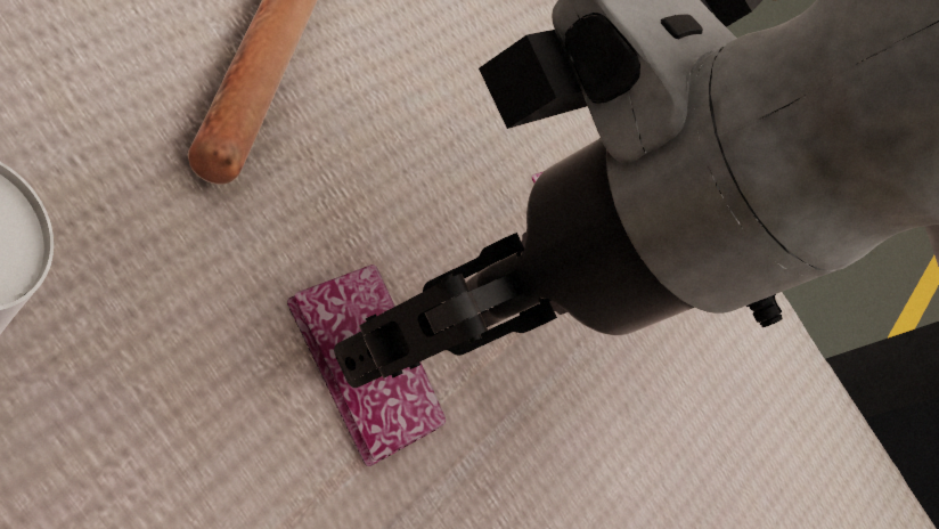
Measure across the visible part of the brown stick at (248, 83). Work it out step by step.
Physical size ≈ 2.5 cm
Endpoints: (225, 73), (274, 96)
Size in the image = sqrt((274 - 225)^2 + (96 - 73)^2) = 54 px
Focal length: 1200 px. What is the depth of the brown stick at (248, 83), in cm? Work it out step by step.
Distance = focal length * physical size / size in the image = 1200 * 2.5 / 54 = 55.6 cm
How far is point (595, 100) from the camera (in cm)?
42.5
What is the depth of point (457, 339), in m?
0.456
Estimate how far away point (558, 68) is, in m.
0.430
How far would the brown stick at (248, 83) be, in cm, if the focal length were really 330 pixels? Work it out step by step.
Distance = focal length * physical size / size in the image = 330 * 2.5 / 54 = 15.3 cm
